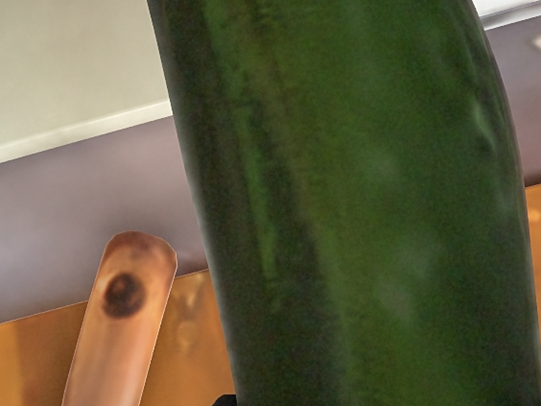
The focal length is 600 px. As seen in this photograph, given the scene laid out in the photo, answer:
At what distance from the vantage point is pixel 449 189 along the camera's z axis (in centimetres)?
7.9

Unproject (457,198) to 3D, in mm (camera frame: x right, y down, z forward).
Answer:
(25, -1, 80)

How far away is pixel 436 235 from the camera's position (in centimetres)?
7.8

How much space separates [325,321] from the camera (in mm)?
75

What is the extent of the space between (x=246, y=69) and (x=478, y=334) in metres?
0.046

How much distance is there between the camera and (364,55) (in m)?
0.077

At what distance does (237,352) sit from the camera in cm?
8.4

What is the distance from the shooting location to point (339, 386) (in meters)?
0.075

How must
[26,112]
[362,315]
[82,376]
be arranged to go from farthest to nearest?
[26,112], [82,376], [362,315]

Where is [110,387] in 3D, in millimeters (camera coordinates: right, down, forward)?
(-54, 62, 211)

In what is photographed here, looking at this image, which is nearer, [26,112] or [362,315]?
[362,315]

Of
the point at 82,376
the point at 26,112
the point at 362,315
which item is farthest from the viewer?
the point at 26,112

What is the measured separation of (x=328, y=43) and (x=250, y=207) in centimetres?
2.4

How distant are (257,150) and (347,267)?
1.9cm

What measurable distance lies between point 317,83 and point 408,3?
0.018 metres

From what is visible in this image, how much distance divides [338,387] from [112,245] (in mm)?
158

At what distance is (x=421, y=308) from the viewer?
0.251ft

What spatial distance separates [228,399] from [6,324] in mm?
171

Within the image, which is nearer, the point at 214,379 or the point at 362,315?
the point at 362,315

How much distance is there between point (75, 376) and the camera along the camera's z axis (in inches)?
8.46

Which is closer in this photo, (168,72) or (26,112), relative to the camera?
(168,72)

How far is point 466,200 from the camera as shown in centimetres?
8.1

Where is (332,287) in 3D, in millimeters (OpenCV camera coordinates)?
(8, 10, 75)
